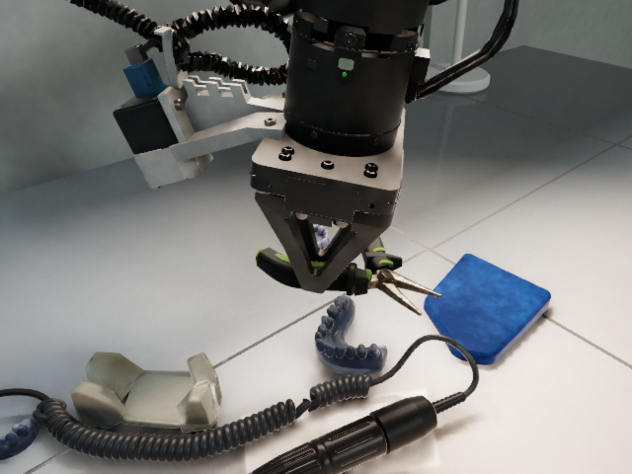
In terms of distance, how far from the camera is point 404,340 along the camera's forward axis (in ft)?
1.25

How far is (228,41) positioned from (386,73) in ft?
1.65

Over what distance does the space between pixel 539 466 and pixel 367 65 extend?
24.9 centimetres

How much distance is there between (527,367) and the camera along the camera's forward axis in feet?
1.17

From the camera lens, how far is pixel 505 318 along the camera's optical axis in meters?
0.38

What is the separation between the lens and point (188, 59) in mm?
252

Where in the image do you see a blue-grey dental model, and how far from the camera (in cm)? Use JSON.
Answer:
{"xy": [341, 362], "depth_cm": 34.6}

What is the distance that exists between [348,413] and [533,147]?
1.596 ft

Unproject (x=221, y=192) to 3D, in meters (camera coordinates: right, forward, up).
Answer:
(-0.106, 0.568, 0.051)

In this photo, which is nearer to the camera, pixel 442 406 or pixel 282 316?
pixel 442 406

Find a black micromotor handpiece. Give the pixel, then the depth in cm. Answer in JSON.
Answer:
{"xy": [391, 433], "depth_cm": 28.9}

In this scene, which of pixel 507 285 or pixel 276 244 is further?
pixel 276 244

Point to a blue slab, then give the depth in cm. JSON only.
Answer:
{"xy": [503, 314], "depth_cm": 38.6}

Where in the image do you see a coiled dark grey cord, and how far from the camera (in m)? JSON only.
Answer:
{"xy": [236, 435], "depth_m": 0.298}

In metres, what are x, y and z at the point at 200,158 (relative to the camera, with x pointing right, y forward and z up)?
(-0.062, 0.274, 0.043)

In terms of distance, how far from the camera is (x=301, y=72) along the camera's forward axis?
8.60 inches

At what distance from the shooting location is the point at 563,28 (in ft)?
3.86

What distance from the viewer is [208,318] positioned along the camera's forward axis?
0.40m

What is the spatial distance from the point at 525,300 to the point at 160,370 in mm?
280

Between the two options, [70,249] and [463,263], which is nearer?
[463,263]

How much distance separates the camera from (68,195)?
56.4cm
